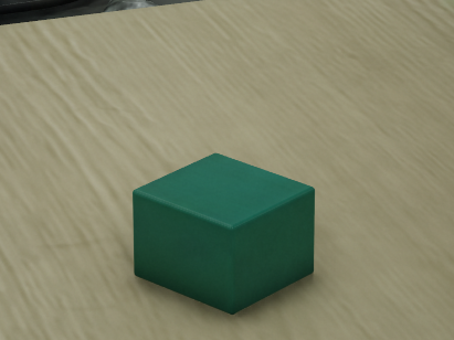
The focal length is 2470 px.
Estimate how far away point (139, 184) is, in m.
0.686
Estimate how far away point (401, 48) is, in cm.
77.6
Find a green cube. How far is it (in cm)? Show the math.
Location: (245, 219)
Opposite edges: (133, 234), (314, 234)
Size in the image = 314 − 133 = 181 px
Real size ≈ 4.6 cm
Depth = focal length × real size / size in the image = 2470 × 4.6 / 181 = 62.8 cm
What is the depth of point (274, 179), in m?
0.627
